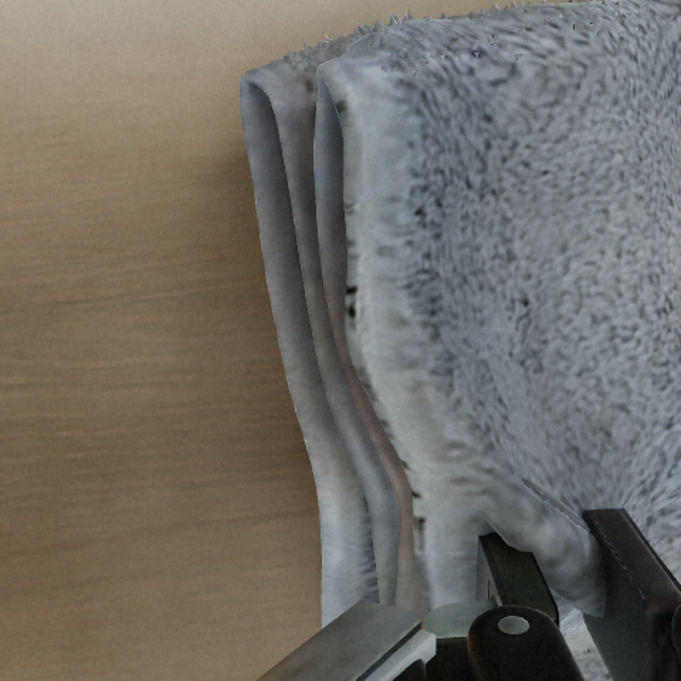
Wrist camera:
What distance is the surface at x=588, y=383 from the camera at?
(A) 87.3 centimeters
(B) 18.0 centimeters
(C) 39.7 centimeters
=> B
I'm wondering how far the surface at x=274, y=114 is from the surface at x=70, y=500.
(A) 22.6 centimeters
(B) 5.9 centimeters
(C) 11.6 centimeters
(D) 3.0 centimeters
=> C
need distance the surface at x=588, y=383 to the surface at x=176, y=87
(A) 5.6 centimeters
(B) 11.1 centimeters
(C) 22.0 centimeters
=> B
